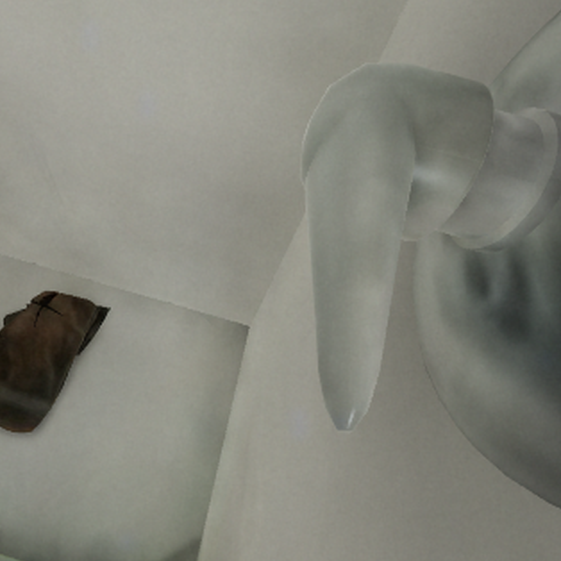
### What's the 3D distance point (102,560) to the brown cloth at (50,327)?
570 millimetres

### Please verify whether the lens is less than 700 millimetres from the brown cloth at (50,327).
no

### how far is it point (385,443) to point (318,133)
168 millimetres

